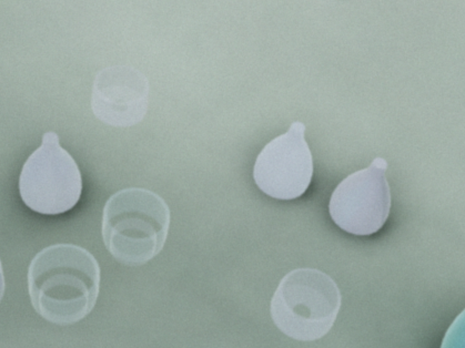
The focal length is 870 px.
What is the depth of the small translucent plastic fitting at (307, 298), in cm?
27.0
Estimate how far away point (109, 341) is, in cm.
25.4
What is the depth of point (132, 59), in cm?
32.2
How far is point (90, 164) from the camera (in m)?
0.291
